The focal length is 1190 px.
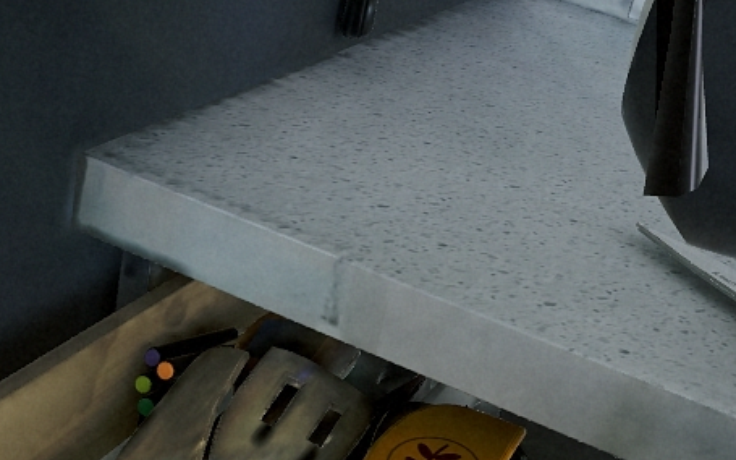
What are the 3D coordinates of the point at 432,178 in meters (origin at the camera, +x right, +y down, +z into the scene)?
(0.034, -0.027, 0.631)

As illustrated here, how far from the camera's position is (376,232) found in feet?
1.83

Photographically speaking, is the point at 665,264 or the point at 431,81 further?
the point at 431,81

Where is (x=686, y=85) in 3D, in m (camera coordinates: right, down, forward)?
(0.021, -0.010, 0.080)

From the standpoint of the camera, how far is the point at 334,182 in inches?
23.62

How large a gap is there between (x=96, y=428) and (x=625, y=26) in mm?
650

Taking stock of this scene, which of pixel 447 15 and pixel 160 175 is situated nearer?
pixel 160 175

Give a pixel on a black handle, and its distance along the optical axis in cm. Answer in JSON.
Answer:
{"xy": [359, 28], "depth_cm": 76.9}

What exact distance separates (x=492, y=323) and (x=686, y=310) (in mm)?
106

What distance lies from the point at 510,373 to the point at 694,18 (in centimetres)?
43.8

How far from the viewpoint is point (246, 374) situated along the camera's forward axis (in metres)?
0.61

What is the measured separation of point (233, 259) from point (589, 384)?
172 mm

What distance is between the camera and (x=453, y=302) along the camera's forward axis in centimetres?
50.9

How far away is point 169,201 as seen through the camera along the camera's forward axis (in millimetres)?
555

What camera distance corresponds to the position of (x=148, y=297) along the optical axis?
0.60 metres

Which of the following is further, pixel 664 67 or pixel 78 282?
pixel 78 282

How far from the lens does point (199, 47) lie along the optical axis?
635mm

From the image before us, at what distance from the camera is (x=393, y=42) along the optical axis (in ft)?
2.78
